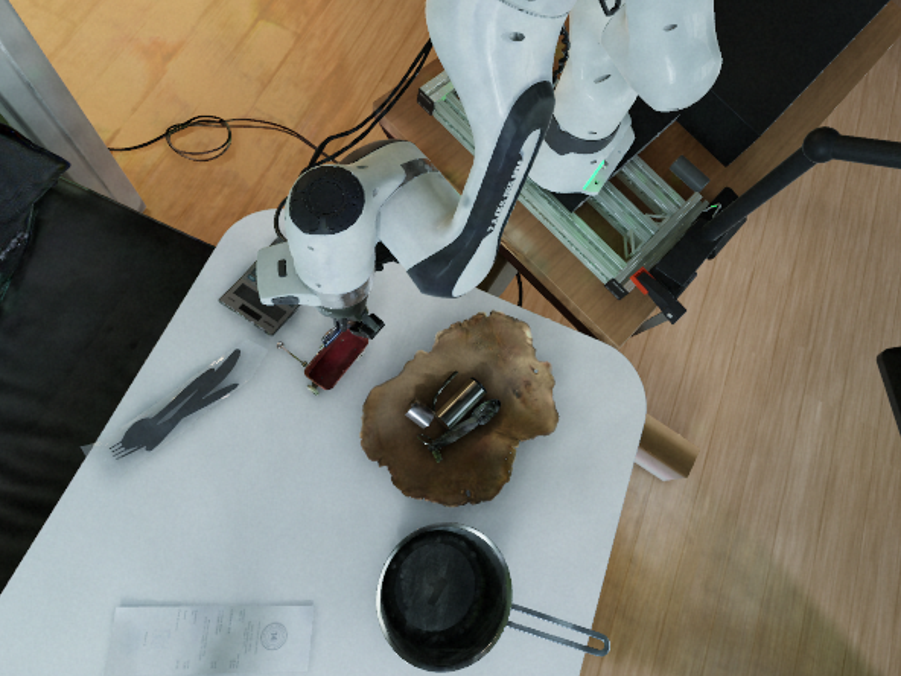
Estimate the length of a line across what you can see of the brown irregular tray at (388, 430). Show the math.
Physical size ≈ 28.7 cm
Opposite edges: (391, 479), (535, 355)
Apparent size = √((535 − 391)² + (479 − 355)²) = 190 px
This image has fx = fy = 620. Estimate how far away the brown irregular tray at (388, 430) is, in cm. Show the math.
Depth = focal length × physical size ÷ apparent size = 620 × 28.7 ÷ 190 = 93.7 cm
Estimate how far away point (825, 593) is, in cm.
177.2
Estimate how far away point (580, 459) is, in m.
0.992
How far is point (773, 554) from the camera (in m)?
1.776
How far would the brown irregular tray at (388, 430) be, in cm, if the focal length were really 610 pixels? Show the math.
Depth = focal length × physical size ÷ apparent size = 610 × 28.7 ÷ 190 = 92.1 cm
